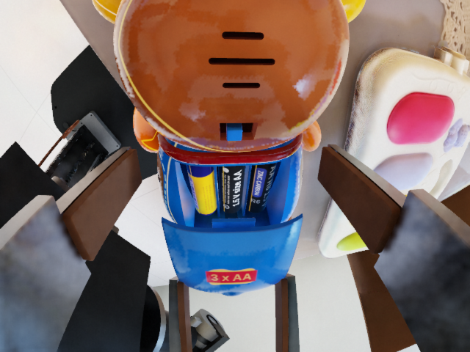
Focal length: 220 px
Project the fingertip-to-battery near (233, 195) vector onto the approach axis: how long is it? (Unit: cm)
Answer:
2.5
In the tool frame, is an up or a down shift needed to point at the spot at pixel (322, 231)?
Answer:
down
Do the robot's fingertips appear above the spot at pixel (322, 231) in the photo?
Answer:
yes
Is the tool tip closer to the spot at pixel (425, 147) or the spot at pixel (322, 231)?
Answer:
spot at pixel (425, 147)
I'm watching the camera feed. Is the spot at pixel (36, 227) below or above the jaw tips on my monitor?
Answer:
below
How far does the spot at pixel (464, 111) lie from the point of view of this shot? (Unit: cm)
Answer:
11.4
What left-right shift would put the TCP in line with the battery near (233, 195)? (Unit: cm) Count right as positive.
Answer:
0.2
